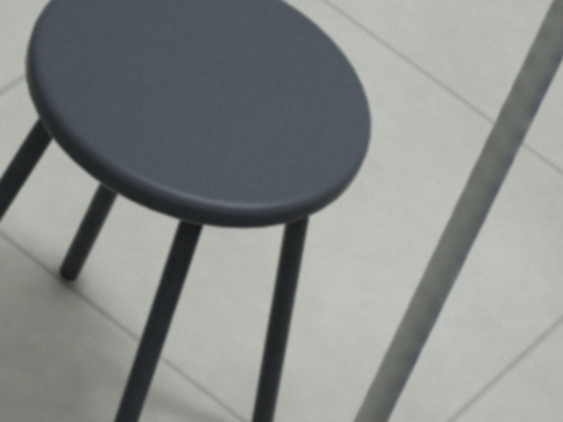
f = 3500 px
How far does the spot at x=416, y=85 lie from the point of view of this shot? 3.95 m
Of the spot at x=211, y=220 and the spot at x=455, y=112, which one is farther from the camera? the spot at x=455, y=112
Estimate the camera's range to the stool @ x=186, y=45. 3.16 m
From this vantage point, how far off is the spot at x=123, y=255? 3.61 m
